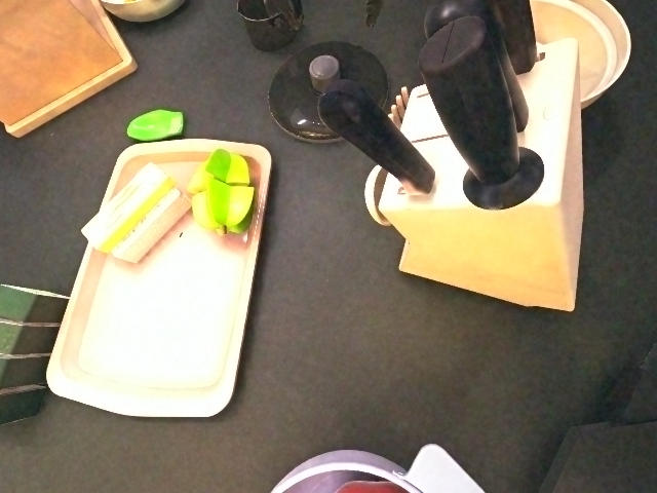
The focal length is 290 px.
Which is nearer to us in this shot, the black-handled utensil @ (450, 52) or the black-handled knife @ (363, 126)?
The black-handled utensil
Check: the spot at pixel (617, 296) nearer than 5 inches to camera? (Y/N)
N
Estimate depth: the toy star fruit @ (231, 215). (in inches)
Roughly 8.5 inches
